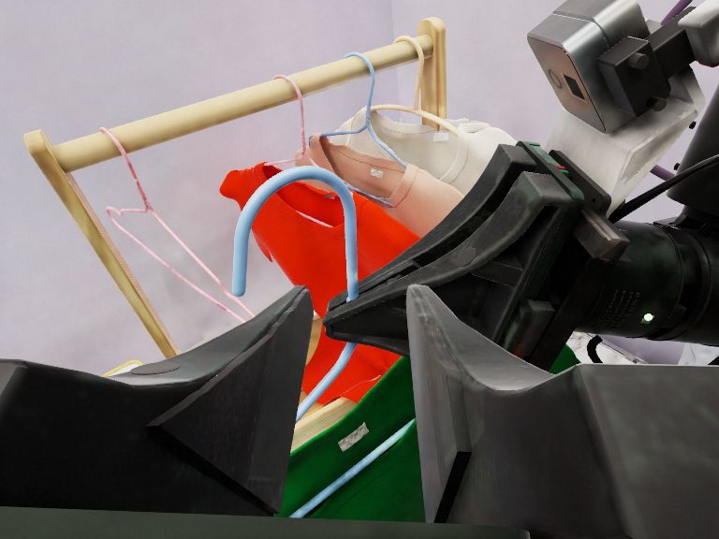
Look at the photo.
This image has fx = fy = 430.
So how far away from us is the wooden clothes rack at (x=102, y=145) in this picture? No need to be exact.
Around 19 inches.
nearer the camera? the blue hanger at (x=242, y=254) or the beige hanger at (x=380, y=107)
The blue hanger.
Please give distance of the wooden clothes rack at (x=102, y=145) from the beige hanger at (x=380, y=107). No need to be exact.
Around 16 inches.
